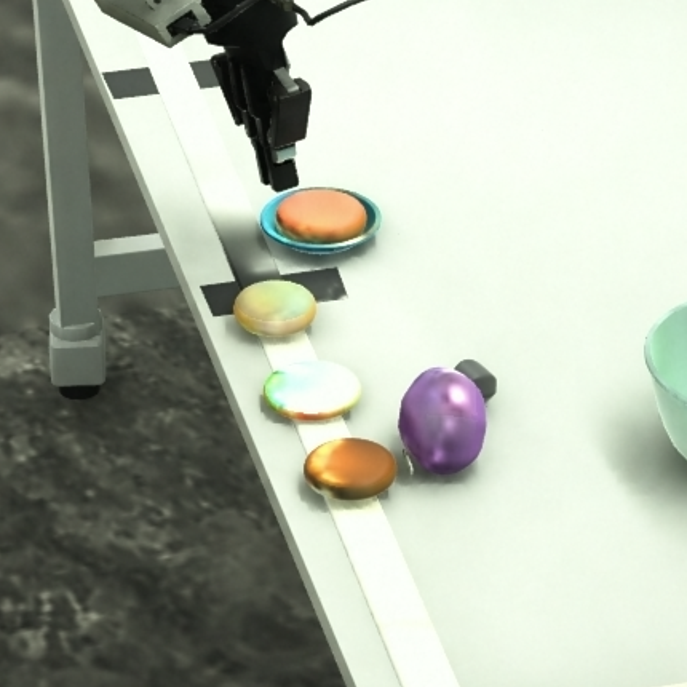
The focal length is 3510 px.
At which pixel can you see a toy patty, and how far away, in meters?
[342,457], 2.449 meters

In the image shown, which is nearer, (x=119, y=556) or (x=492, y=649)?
(x=492, y=649)

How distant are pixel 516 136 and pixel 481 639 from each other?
0.682 m

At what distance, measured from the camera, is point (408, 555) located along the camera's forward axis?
2.383 m

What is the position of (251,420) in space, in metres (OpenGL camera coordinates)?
(-0.066, -0.056, -2.524)

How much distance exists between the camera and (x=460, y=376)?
2454mm

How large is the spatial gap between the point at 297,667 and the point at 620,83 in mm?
872

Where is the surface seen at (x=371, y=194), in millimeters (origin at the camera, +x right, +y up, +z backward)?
(22, 119, -2799)

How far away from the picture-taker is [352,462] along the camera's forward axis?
2443 millimetres

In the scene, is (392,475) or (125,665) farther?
(125,665)

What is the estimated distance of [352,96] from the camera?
9.640 ft

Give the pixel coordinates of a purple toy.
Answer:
(451, 414)

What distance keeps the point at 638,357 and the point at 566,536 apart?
0.773 feet

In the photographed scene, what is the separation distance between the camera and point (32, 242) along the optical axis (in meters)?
4.296

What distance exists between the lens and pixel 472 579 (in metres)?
2.359

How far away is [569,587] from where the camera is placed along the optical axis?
235.0 cm

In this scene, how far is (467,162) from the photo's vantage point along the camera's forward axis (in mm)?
2842

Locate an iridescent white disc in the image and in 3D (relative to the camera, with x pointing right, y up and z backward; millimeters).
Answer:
(313,387), at (-21, -32, -2537)

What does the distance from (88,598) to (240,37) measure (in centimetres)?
118.9
